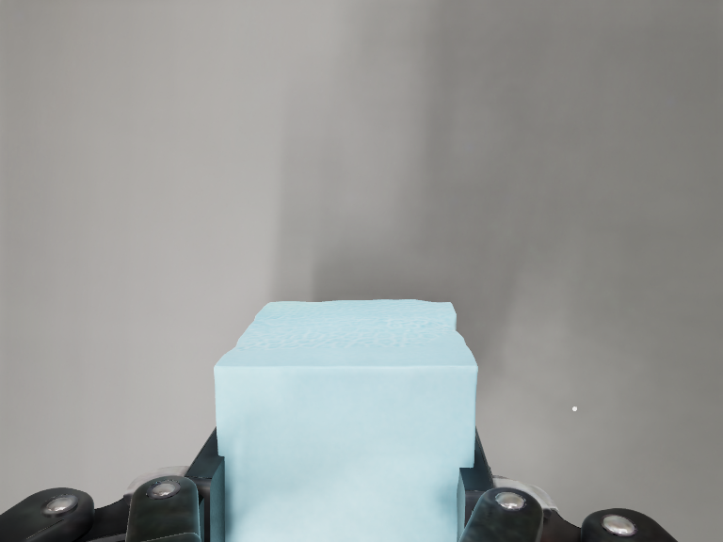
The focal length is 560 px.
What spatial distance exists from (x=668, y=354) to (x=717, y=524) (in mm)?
73

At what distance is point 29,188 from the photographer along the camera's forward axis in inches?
8.54

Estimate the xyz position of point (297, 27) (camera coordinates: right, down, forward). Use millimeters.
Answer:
(-24, -89, 205)

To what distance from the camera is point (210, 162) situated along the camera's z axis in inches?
8.38

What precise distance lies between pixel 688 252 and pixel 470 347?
0.290 feet

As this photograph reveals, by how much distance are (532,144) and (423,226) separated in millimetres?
50

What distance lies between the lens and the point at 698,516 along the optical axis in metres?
0.223

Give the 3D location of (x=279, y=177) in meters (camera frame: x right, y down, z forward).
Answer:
(-0.031, -0.035, 0.213)

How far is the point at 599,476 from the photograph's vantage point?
223 millimetres

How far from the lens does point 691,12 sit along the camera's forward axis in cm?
19.9

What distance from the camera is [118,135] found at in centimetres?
21.3

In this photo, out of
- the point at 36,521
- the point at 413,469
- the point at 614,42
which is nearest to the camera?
the point at 36,521

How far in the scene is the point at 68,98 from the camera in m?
0.212

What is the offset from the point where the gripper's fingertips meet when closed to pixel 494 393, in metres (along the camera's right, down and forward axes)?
(0.055, -0.001, 0.062)

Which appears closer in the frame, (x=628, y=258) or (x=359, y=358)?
(x=359, y=358)

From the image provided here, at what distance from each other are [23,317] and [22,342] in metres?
0.010

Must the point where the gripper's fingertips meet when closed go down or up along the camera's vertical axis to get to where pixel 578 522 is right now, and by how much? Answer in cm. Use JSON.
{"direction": "down", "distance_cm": 5.2}

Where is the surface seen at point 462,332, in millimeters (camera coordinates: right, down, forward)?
(39, 24, 217)

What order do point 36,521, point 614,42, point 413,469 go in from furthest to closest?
point 614,42 → point 413,469 → point 36,521

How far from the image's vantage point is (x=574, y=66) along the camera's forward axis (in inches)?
7.99

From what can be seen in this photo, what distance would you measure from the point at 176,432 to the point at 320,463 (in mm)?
123

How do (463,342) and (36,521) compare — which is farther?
(463,342)

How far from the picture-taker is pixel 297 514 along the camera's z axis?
5.05 inches

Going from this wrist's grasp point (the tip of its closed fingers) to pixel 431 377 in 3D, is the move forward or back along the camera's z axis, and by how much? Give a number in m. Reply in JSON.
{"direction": "back", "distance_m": 0.036}

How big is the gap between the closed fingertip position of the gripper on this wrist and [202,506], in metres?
0.051

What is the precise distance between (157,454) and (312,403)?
0.136 metres

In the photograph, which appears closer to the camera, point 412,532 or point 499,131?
point 412,532
